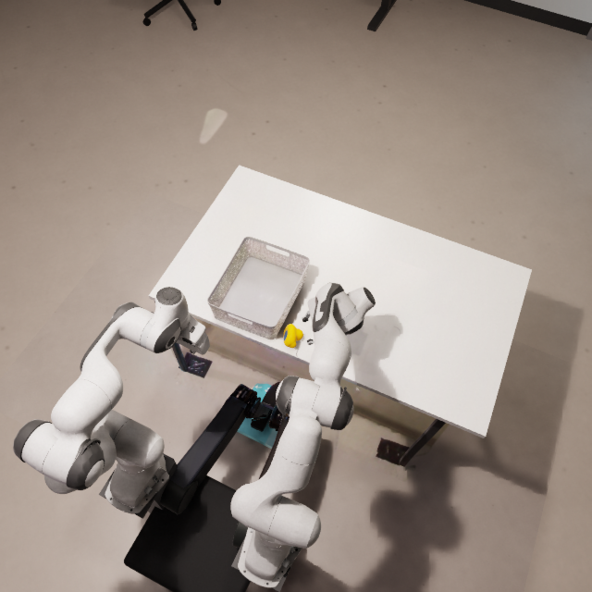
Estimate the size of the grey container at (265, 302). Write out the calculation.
Actual span ≈ 35.8 cm
Edges: (237, 327), (277, 246)
Span in pixels = sqrt((277 - 237)^2 + (327 - 246)^2) = 90 px
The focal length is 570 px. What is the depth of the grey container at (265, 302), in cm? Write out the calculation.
Depth = focal length * actual span / span in pixels = 570 * 35.8 / 90 = 226.7 cm
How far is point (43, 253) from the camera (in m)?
3.239
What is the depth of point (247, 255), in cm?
233.3
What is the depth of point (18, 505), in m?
2.537
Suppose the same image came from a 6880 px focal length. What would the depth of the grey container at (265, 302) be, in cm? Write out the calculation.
Depth = focal length * actual span / span in pixels = 6880 * 35.8 / 90 = 2736.7 cm
